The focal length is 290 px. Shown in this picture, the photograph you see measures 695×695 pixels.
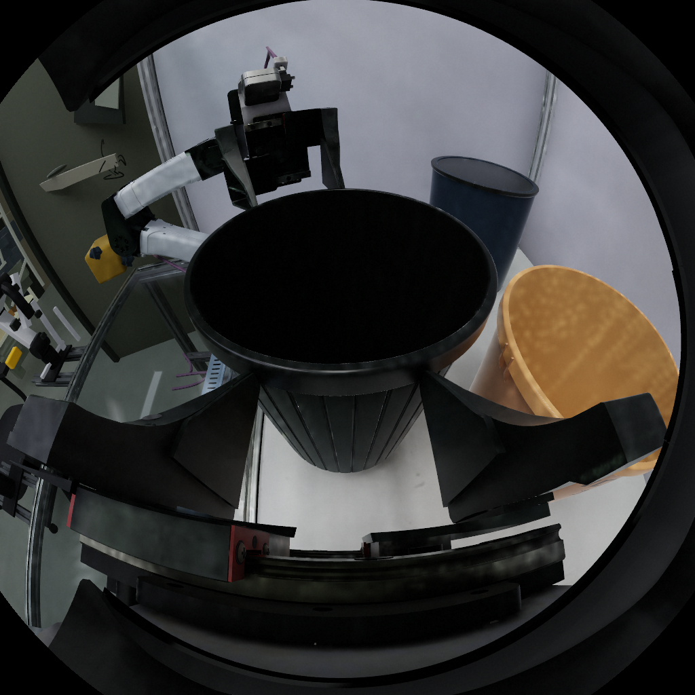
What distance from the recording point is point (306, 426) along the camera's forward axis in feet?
0.717

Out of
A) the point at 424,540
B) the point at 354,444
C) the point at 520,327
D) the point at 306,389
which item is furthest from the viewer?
the point at 520,327

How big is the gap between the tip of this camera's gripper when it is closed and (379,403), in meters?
0.047

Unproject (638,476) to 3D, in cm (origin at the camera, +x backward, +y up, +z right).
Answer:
(-32.3, -25.0, 56.3)

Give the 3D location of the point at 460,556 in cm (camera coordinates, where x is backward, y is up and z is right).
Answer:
(-3.1, -2.9, 1.6)

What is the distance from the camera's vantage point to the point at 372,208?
292 mm

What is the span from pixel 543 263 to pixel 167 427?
3.138ft

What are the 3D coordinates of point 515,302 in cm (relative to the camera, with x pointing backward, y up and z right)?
(-29.0, 5.1, 18.9)

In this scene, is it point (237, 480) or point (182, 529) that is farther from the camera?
point (237, 480)

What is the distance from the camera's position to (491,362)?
25.7 centimetres

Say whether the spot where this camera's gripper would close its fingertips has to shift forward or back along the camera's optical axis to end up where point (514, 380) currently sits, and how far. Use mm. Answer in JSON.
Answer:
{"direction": "forward", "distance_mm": 50}

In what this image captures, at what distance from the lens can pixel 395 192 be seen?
0.725 meters

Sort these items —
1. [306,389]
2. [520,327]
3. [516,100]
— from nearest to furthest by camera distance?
[306,389]
[520,327]
[516,100]

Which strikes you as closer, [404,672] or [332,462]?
[404,672]

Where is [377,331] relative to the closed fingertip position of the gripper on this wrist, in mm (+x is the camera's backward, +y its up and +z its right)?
(-268, 34, 49)

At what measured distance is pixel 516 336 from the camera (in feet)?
1.157

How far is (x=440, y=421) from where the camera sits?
12.5cm

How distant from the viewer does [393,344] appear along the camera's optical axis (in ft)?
1.342

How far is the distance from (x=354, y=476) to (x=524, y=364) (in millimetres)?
298

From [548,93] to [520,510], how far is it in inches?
36.80

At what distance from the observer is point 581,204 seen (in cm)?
50.6

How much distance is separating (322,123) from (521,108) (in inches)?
26.05

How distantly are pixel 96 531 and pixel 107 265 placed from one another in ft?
3.987

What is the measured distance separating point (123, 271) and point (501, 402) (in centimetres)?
122.4

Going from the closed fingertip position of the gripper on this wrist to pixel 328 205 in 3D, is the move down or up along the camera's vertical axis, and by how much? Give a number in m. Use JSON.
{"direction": "up", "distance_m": 0.166}

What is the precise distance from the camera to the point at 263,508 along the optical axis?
36.8cm

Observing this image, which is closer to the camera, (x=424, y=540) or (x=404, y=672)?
(x=404, y=672)
